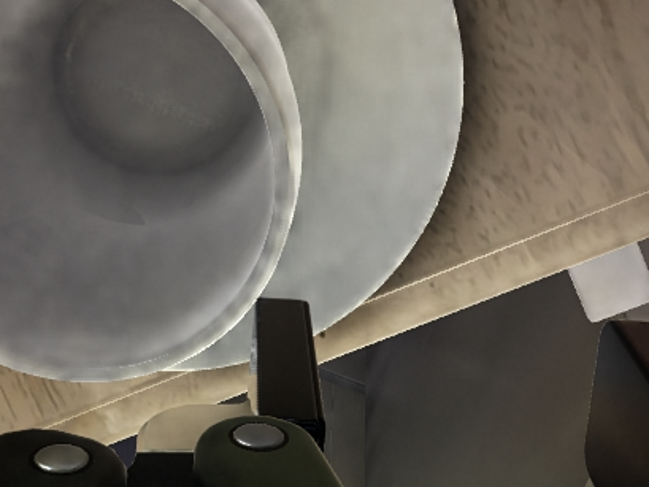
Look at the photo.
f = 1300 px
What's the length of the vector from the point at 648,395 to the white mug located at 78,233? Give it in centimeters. 21.7 centimeters
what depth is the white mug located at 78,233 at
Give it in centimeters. Looks like 34.1 centimeters.
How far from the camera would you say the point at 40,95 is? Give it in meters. The point at 40,95 sits about 0.362 meters away.
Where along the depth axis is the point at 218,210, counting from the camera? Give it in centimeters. It's roughly 34.7 centimeters from the lens.
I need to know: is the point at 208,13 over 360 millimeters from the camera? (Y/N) N
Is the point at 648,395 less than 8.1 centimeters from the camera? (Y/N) N
